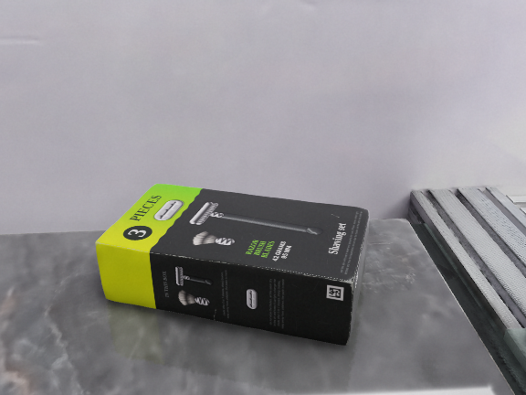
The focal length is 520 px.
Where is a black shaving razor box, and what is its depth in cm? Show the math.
Position in the image: (193, 251)
Endpoints: (106, 229), (362, 278)
Apparent span = √((362 - 106)² + (278 - 229)²) = 261 px
True span ≈ 18.3 cm
Distance from the camera = focal length · true span / apparent span = 520 · 18.3 / 261 = 36.5 cm
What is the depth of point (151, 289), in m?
0.369
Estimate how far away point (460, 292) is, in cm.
40.2
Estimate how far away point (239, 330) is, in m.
0.357
